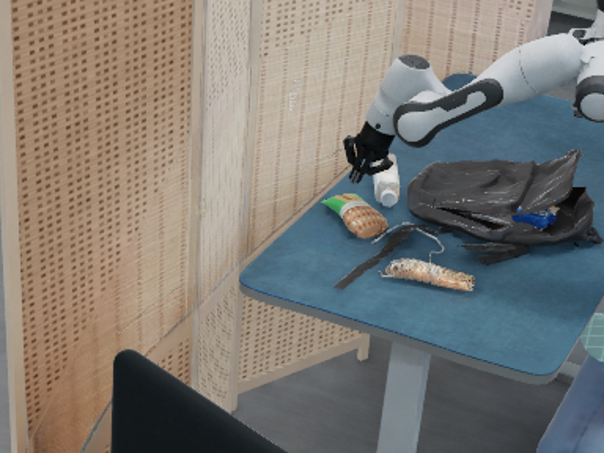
The point at (106, 250) and the black backpack at (574, 222): distance?
[A] 2.1 m
[B] 1.1 m

[B]

The point at (150, 205) — depth?
[A] 4.7 m
[B] 3.2 m

[B]

Say the depth of the black backpack at (574, 222).
[A] 3.6 m
[B] 6.3 m

[A]

I'd like the distance from the camera to the point at (471, 18).
[A] 1.2 m
[B] 2.3 m
[C] 4.3 m

[C]

